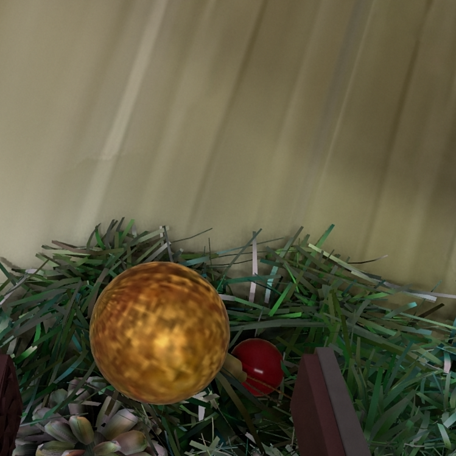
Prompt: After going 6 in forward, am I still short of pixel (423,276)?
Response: No

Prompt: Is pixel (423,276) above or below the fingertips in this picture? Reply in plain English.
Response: Pixel (423,276) appears above the fingertips in the picture.

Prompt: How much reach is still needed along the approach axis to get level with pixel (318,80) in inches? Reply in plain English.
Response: Close to 5.3 in.

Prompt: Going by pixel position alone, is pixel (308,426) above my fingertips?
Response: No.

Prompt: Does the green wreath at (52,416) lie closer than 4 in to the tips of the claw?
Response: Yes

